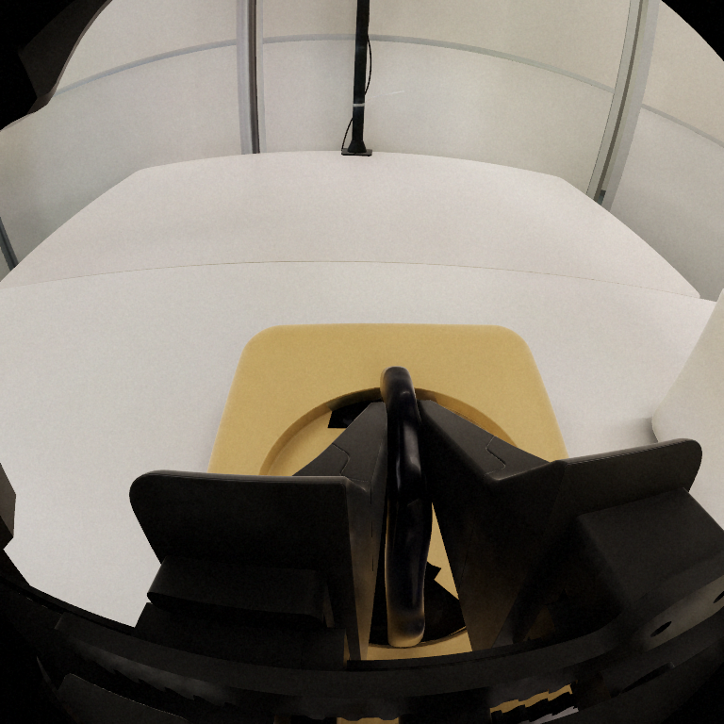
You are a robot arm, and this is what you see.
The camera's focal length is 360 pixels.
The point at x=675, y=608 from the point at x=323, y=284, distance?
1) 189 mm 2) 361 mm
2) 361 mm
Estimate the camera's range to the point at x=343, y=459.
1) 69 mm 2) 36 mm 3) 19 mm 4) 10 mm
1) 69 mm
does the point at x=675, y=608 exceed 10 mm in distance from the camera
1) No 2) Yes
2) Yes
